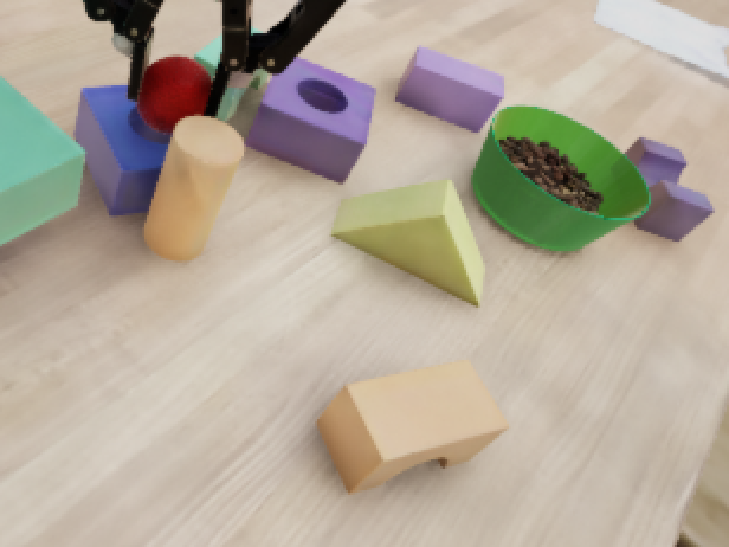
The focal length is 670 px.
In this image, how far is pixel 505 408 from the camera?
0.406 metres

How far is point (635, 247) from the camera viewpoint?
573 mm

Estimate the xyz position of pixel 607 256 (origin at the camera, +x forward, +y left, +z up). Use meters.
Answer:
(0.549, -0.169, 0.014)

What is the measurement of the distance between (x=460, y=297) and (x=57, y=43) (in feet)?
1.094

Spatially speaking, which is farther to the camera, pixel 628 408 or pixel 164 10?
pixel 164 10

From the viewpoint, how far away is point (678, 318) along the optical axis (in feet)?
1.749

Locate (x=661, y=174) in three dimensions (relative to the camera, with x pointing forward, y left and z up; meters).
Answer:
(0.614, -0.231, 0.084)

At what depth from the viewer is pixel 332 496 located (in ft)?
1.058

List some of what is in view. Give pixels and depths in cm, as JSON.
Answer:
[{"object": "orange block", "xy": [391, 441], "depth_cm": 30.8}, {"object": "white paper sheet", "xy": [680, 29], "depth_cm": 96.5}, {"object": "red strawberry", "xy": [181, 93], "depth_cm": 33.3}, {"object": "small plain purple block", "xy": [443, 79], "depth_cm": 55.9}]

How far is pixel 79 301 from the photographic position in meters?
0.322

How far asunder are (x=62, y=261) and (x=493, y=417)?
9.06 inches

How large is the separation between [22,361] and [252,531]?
0.427 feet

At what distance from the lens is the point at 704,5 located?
1089mm

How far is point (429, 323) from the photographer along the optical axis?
42.4 centimetres

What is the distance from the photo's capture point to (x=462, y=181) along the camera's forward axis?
53.9 centimetres

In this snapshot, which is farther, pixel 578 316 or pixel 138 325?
pixel 578 316

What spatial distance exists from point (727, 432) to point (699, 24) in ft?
1.723

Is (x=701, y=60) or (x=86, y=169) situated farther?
(x=701, y=60)
